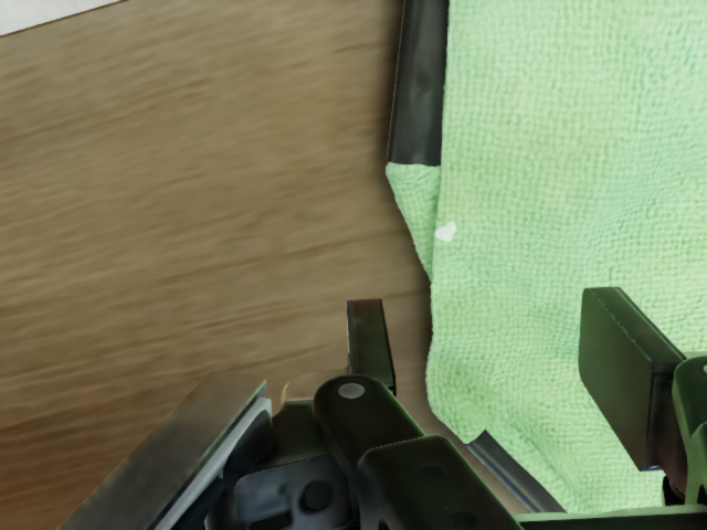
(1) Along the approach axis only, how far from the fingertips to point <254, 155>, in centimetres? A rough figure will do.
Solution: 6
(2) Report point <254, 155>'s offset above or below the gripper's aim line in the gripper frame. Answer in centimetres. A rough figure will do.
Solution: up: 3
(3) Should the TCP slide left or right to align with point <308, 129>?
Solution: left
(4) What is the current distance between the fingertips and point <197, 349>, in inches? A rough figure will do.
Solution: 4
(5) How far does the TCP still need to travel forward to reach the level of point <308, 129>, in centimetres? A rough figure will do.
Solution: 6
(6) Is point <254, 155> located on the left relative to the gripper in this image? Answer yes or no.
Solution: Yes.
